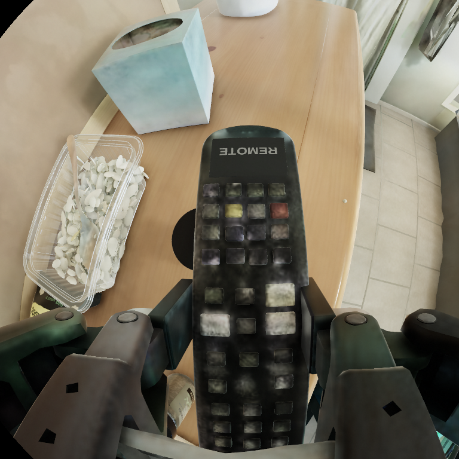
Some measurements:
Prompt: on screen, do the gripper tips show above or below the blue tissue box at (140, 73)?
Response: The gripper tips appear below the blue tissue box at (140, 73) in the picture.

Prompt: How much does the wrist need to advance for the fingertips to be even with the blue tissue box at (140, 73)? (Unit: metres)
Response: The blue tissue box at (140, 73) is 0.094 m ahead.

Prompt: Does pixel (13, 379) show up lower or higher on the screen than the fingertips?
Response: In the frame, pixel (13, 379) appears lower than the fingertips.

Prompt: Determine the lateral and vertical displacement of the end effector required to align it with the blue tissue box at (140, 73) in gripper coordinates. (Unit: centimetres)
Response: The sideways and vertical offset from the gripper's axis to the blue tissue box at (140, 73) is 11.9 cm to the left and 18.8 cm up.

